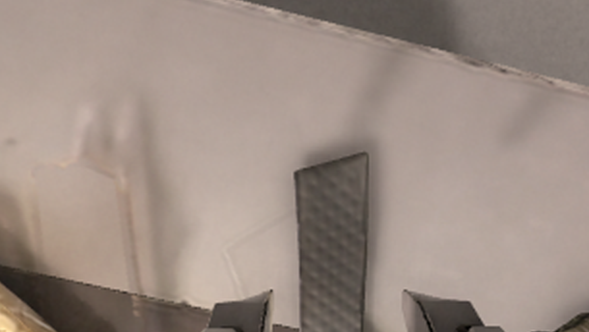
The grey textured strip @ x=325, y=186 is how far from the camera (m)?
0.247 m
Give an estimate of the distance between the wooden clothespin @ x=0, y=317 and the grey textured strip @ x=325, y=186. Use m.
0.094 m
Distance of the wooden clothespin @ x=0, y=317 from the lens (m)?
0.247 m
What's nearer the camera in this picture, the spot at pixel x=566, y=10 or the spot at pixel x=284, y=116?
The spot at pixel x=284, y=116
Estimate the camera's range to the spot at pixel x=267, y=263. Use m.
0.256 m
